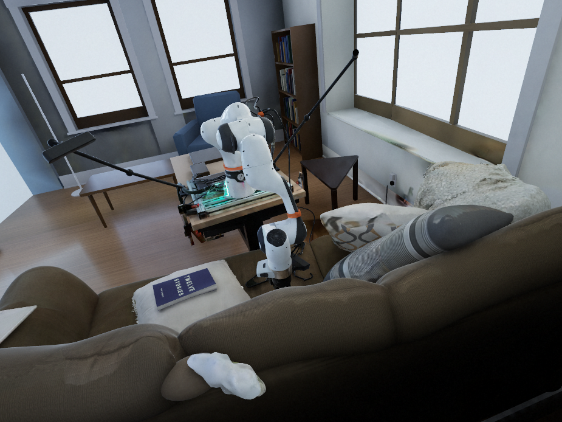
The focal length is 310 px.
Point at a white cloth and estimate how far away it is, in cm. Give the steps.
Position in the image: (222, 372)
Opposite edges: (190, 356), (264, 392)
Size in pixels = √((264 − 190)² + (392 − 356)²) = 82 px
Actual size ≈ 17.7 cm
Distance from the camera = focal length × actual size / size in pixels = 310 × 17.7 / 82 = 66.9 cm
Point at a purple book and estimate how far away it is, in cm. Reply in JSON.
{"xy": [187, 286], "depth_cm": 121.2}
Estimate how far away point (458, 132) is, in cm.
213.0
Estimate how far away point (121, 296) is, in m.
1.43
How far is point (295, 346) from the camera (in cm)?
73.1
